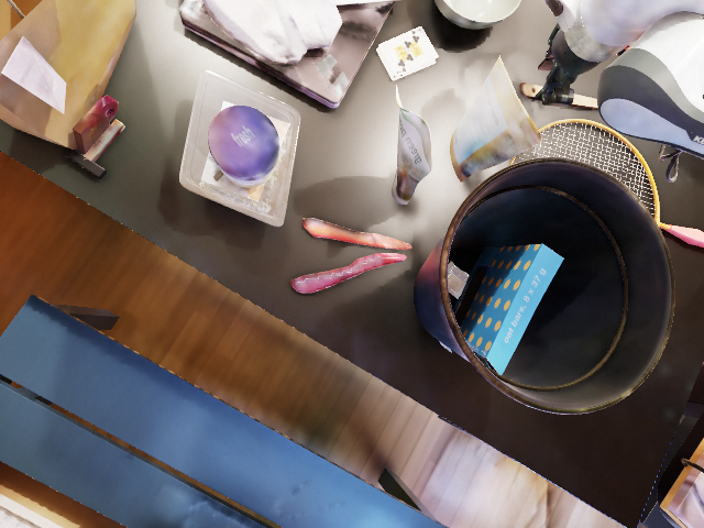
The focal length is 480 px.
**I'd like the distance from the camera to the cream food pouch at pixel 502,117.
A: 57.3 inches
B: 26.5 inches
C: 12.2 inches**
B

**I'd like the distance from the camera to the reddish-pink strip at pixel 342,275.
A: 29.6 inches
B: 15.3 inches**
A

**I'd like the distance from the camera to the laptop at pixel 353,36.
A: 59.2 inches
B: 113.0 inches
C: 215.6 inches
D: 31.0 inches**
D

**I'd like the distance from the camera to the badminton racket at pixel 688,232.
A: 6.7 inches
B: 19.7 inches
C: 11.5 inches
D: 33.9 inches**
D

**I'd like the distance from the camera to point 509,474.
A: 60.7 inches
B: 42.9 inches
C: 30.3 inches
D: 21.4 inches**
A

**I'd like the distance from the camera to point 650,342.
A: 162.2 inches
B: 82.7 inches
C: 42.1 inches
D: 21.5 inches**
D

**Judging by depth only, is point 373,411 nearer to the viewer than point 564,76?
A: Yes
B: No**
B

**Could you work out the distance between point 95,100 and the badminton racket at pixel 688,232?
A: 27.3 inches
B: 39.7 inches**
B

